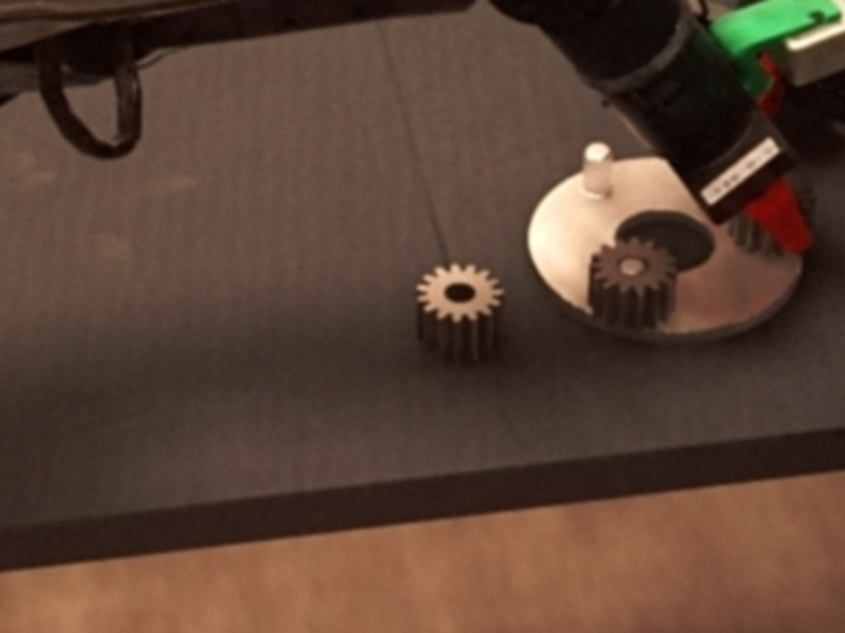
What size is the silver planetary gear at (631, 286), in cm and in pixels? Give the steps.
True size ~ 4.4 cm
Edge pixels: (628, 325), (636, 237)
Apparent size = sqrt((636 - 628)**2 + (325 - 237)**2) = 88 px
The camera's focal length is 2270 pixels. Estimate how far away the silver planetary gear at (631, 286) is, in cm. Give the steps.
Distance = focal length * true size / apparent size = 2270 * 4.4 / 88 = 113.5 cm
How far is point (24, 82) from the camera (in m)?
0.972
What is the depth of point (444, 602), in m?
2.133
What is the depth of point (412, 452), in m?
1.047
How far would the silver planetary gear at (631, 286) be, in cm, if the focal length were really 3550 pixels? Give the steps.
Distance = focal length * true size / apparent size = 3550 * 4.4 / 88 = 177.5 cm
